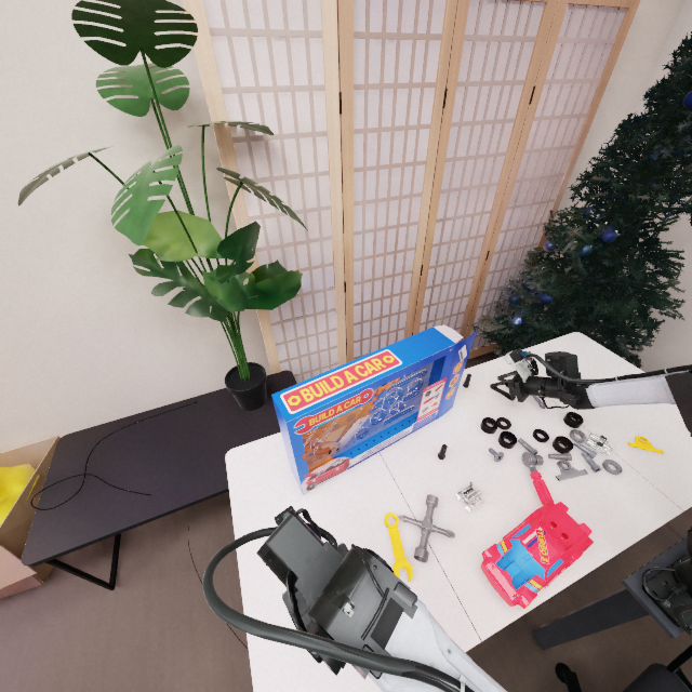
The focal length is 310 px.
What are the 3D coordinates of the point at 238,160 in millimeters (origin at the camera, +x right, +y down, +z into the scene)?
(-340, -585, 978)

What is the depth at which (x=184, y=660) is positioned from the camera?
1.091m

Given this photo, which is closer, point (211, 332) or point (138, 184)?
point (138, 184)

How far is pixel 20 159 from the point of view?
849mm

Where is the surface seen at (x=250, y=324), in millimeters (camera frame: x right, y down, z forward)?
(-443, -98, 1434)

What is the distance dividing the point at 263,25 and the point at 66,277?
983 millimetres

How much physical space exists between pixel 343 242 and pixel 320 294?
0.820 ft

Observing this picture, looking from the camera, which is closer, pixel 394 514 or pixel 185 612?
pixel 394 514

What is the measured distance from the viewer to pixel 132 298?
1173 mm

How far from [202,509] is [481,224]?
1.918 metres

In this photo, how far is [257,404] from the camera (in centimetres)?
136.9

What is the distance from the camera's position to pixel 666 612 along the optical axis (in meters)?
0.593

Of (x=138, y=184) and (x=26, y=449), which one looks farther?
(x=26, y=449)

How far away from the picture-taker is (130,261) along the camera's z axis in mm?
1095

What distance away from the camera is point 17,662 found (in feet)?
3.589

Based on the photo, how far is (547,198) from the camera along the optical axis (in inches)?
61.60

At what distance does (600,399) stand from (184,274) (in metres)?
1.230
